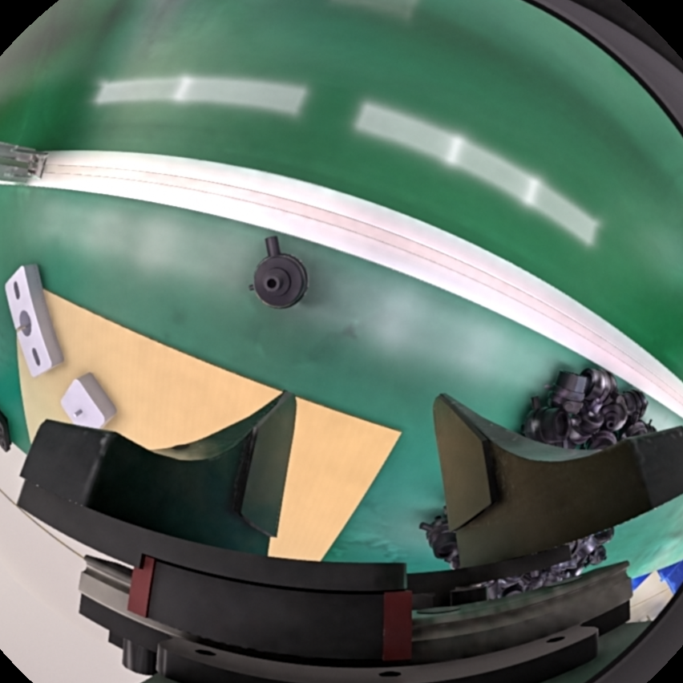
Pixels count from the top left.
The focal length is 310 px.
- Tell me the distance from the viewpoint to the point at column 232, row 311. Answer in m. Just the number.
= 0.225
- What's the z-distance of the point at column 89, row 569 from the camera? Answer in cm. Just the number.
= 2.6
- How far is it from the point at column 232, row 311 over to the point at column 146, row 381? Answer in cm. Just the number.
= 10.9
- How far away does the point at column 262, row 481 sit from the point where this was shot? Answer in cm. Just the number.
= 9.4
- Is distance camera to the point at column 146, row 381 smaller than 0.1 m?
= Nope
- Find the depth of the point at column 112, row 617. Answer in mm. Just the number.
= 21
